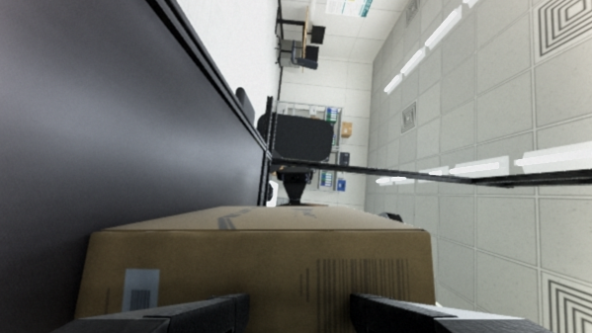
### Does the spot at (437, 176) appear deeper in the image than the spot at (224, 123)?
Yes.

### Does the spot at (266, 184) appear deeper in the image than the spot at (244, 326)?
Yes.

### Does the spot at (126, 41) appear deeper in the image than the spot at (32, 184)?
Yes.

### Let me check the distance from the spot at (32, 184) to the spot at (437, 176). Report lengths in centimeters. Use a full sentence.
A string stretched from the spot at (32, 184) to the spot at (437, 176) would measure 94.7 cm.

### Could you estimate how far the spot at (83, 188) is from the camera, in centimeters? Use a full sentence.
The spot at (83, 188) has a depth from the camera of 11.2 cm.

